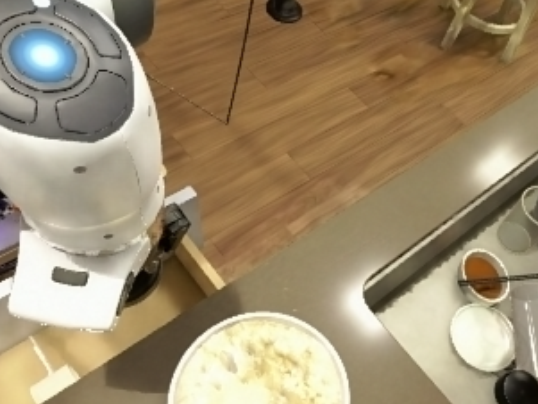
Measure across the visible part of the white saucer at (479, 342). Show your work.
Real size ≈ 10.9 cm
Edges: (482, 305), (482, 369)
Size in pixels = 369 - 305 = 64 px
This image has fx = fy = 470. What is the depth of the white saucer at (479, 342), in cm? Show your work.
Depth = focal length · real size / size in pixels = 470 · 10.9 / 64 = 80.0 cm
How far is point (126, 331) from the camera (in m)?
0.674
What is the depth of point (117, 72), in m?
0.212
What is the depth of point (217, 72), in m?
1.974
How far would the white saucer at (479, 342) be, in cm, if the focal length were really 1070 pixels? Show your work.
Depth = focal length · real size / size in pixels = 1070 · 10.9 / 64 = 182.2 cm
